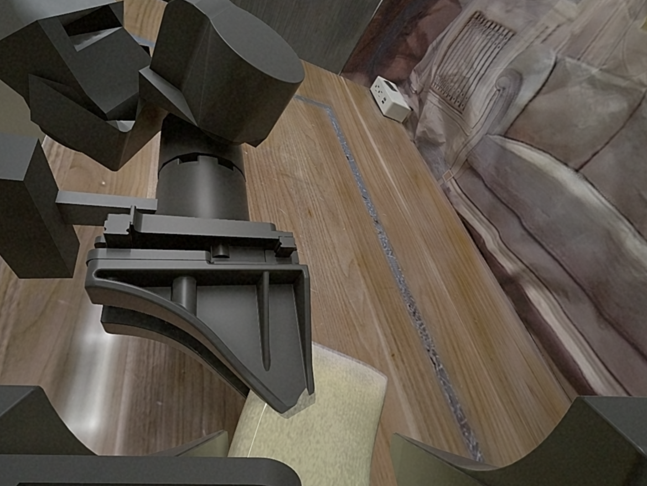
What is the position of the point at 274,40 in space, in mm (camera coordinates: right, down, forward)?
(-28, -117, 178)

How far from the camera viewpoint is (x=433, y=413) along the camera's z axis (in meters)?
0.38

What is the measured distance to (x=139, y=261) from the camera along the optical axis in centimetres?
13.7

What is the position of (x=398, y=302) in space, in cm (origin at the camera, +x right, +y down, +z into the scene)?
(11.2, 8.9, 46.0)

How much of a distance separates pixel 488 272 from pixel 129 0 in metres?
0.92

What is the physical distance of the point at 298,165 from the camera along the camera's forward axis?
1.807ft

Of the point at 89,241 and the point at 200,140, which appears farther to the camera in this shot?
the point at 89,241

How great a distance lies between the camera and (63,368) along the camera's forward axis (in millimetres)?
246

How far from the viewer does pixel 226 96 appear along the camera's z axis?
162 mm

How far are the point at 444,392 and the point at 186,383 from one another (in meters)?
0.31

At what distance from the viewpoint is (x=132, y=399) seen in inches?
10.00

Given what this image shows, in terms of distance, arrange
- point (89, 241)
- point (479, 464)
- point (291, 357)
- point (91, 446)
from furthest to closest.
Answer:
point (89, 241) → point (91, 446) → point (291, 357) → point (479, 464)

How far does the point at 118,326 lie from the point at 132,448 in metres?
0.14

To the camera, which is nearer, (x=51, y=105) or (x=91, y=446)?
(x=51, y=105)

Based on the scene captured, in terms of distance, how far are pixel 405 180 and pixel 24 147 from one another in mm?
666

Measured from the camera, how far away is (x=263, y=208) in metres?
0.45

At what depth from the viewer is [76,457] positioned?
3.5 cm
